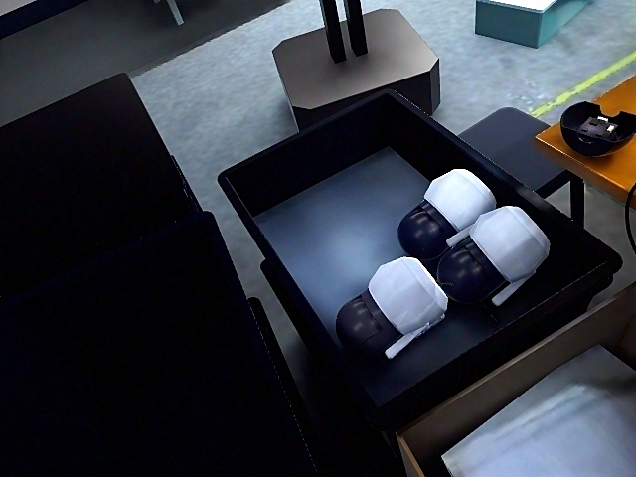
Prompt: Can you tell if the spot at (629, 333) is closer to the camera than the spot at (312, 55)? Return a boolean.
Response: True

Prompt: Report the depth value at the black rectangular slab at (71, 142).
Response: I'd estimate 130.8 cm.

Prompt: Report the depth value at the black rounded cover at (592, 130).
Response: Estimated at 74.7 cm.

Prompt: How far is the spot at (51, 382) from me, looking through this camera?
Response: Close to 99.6 cm.

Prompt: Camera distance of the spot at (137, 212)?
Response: 107.2 cm from the camera.

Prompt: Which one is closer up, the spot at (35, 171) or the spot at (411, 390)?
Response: The spot at (411, 390) sits closer.

